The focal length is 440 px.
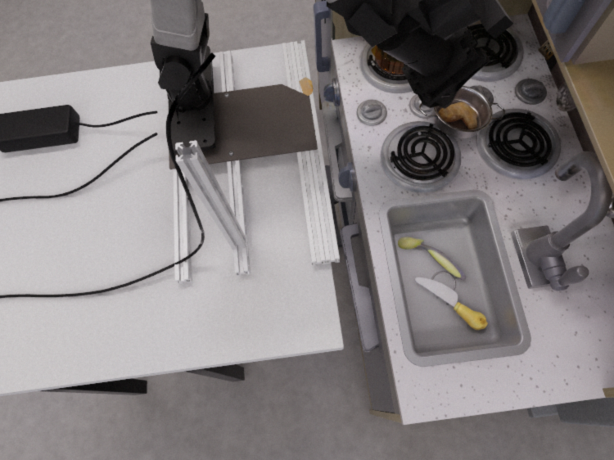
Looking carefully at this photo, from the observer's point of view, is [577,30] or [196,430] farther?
[196,430]

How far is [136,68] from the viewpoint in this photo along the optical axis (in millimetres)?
794

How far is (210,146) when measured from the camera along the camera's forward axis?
2.234 ft

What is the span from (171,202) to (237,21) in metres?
1.249

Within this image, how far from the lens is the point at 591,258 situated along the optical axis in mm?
679

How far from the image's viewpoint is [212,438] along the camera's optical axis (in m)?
1.169

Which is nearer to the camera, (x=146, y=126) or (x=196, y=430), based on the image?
(x=146, y=126)

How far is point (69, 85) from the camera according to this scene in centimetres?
78.7

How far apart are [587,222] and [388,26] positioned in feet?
1.088

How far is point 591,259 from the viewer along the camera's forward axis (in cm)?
67.9

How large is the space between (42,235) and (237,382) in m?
0.706

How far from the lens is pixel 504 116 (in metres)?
0.756

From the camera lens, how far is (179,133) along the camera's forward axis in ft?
2.259

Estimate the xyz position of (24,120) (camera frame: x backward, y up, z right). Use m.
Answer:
(-0.722, 0.177, -0.459)

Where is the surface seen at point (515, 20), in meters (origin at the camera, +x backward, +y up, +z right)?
(-0.854, 0.401, 0.400)

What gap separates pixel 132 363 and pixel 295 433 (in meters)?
0.690

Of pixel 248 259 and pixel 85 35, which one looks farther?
pixel 85 35
